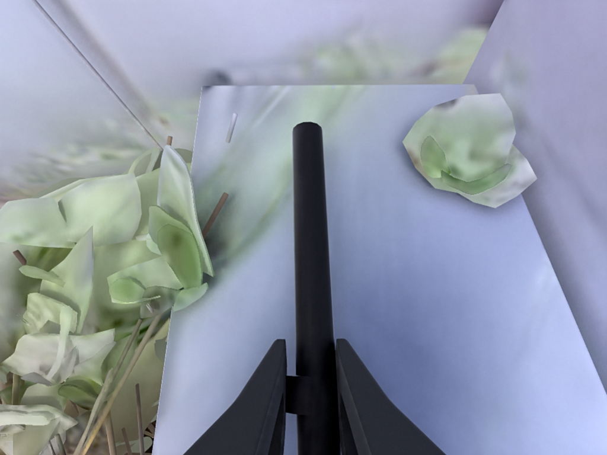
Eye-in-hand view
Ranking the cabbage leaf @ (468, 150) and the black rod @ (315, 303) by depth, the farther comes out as the cabbage leaf.
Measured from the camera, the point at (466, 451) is 128 mm away.
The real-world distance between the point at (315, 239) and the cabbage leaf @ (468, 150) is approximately 109 mm.
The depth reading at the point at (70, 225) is 192 mm.
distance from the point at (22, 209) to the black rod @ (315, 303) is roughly 183 mm
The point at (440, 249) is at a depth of 167 mm.
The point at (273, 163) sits 194 mm from the camera.
